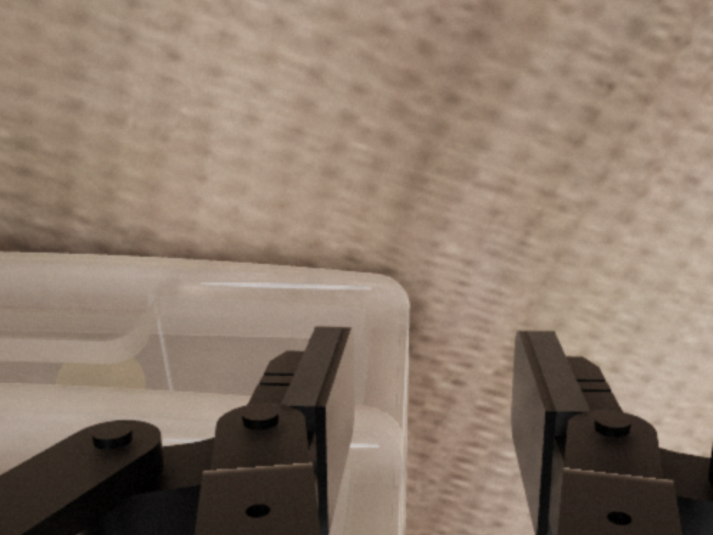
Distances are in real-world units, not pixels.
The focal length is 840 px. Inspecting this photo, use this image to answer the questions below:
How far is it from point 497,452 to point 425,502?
1.35 inches

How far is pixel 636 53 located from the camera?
0.20 m

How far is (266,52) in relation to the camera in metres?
0.21

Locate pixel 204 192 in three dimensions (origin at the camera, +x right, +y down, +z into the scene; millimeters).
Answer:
(-41, -20, 235)

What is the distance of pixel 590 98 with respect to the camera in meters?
0.21

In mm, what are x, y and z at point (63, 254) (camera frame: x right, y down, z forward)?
(-83, -3, 246)

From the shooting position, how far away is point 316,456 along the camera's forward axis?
12.4 centimetres

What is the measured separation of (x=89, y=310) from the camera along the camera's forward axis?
25.0cm

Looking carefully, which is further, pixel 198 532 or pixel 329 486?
pixel 329 486

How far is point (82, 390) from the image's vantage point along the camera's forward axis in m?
0.20

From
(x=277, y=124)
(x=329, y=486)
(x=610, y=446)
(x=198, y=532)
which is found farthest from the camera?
(x=277, y=124)

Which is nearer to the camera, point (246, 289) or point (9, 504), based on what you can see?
point (9, 504)

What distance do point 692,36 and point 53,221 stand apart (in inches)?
7.01

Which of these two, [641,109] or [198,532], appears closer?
[198,532]

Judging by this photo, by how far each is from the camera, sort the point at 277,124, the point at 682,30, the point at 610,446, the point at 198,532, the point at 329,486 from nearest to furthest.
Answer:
the point at 198,532 < the point at 610,446 < the point at 329,486 < the point at 682,30 < the point at 277,124

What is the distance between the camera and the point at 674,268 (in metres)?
0.23

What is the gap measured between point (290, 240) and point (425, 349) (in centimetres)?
5.4

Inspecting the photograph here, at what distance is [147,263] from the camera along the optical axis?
24.2 cm

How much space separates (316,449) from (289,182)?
0.389ft

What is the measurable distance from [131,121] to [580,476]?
0.560 feet

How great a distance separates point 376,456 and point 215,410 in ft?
0.12

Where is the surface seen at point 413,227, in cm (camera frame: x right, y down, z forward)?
(1.6, -1.1, 23.5)

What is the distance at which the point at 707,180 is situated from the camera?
22.0 centimetres
